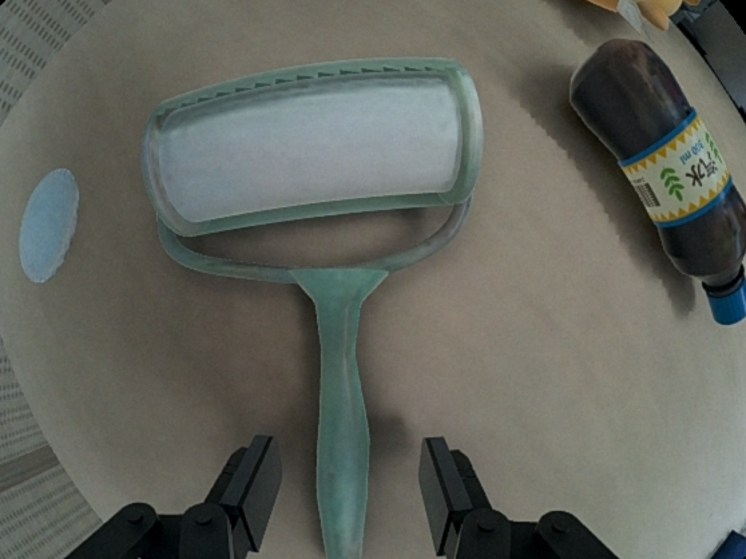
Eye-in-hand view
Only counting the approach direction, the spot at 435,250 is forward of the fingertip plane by 1.6 cm.
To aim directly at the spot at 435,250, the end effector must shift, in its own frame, up.
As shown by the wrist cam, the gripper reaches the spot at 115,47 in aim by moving up.
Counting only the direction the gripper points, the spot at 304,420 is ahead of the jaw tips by 2.2 cm.
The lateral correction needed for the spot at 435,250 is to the right.
